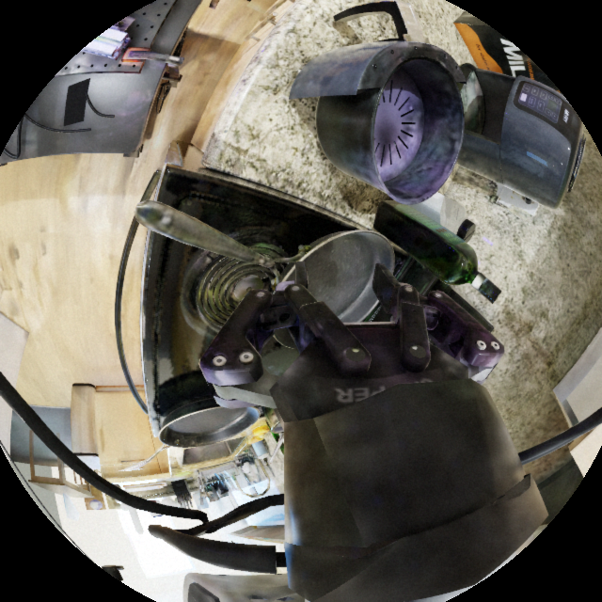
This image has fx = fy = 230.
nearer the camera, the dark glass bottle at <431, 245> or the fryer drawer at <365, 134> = The fryer drawer.
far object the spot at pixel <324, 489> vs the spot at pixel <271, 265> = The spot at pixel <271, 265>.
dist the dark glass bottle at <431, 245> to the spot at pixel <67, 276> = 66.0 in.
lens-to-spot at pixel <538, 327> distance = 13.4 in.
